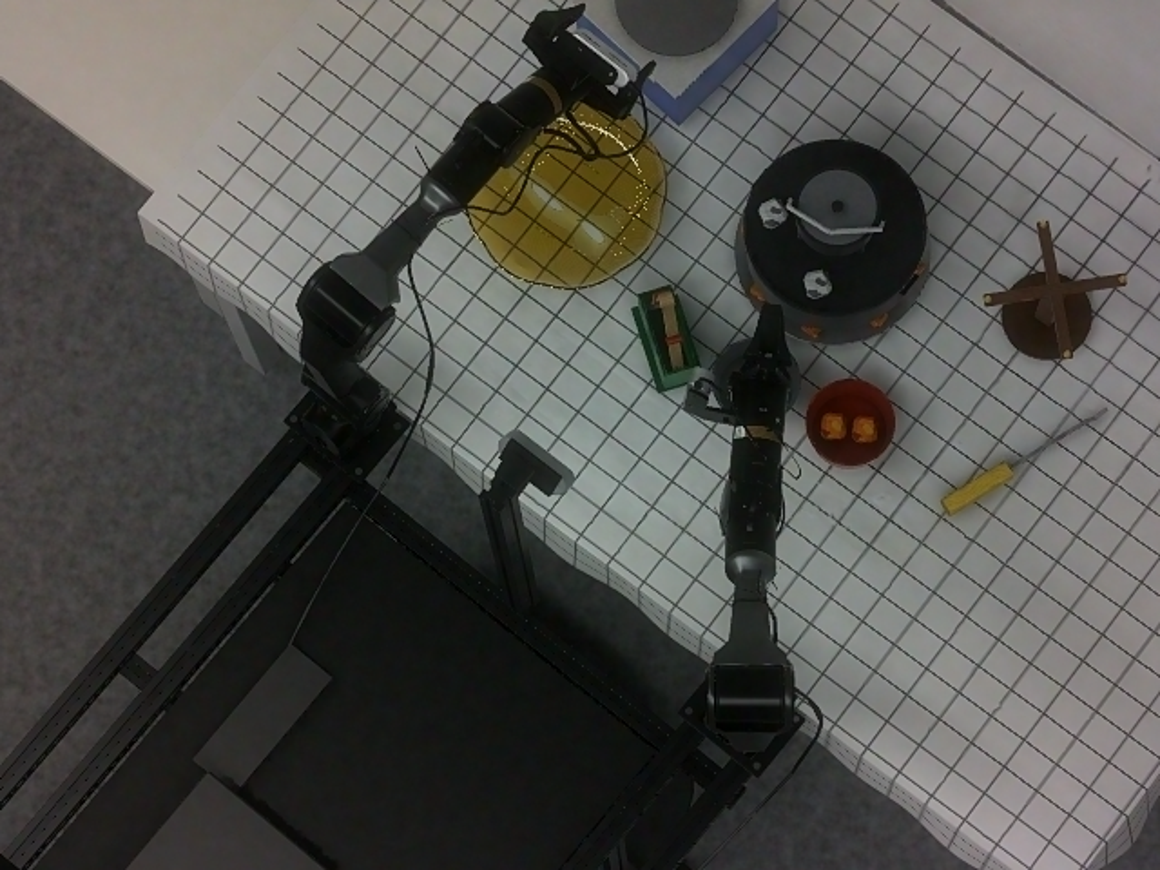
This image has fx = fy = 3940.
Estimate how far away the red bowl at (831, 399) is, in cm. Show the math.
True size ~ 11.1 cm
Edge pixels: (818, 454), (881, 391)
Size in pixels = sqrt((881 - 818)**2 + (454 - 391)**2) = 89 px
Depth = focal length * true size / size in pixels = 3940 * 11.1 / 89 = 491.4 cm
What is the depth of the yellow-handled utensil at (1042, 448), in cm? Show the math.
True size ~ 23.4 cm
Edge pixels: (944, 508), (1107, 409)
Size in pixels = sqrt((1107 - 944)**2 + (508 - 409)**2) = 191 px
Depth = focal length * true size / size in pixels = 3940 * 23.4 / 191 = 482.7 cm
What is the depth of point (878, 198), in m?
4.646
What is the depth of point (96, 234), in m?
5.644
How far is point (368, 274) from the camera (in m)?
4.364
